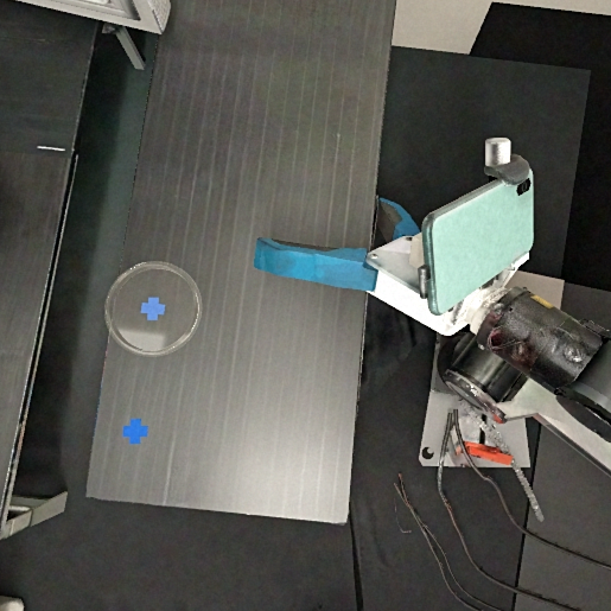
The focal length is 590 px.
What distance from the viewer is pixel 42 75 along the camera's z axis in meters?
0.641

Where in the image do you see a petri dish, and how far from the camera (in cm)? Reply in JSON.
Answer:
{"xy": [140, 319], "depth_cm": 59.8}

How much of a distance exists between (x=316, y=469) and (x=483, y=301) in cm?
23.3

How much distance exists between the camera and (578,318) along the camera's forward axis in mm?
749

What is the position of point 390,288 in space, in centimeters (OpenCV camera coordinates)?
(7.3, -1.4, 50.3)

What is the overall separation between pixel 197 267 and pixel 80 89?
0.232 metres

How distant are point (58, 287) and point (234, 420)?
0.330 metres

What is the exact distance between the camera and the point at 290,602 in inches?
27.73

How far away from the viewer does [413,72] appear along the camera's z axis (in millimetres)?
797

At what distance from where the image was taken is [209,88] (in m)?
0.633

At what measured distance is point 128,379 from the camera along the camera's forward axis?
1.938 ft

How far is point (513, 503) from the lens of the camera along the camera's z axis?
2.338 feet

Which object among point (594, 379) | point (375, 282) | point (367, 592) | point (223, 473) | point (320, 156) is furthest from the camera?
point (367, 592)

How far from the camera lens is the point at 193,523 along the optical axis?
2.361 ft

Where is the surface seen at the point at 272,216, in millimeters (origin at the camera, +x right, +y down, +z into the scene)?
(-34, -92, 611)

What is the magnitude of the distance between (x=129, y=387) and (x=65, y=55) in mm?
361

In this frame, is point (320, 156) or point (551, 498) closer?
point (320, 156)

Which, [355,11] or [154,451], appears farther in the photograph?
[355,11]
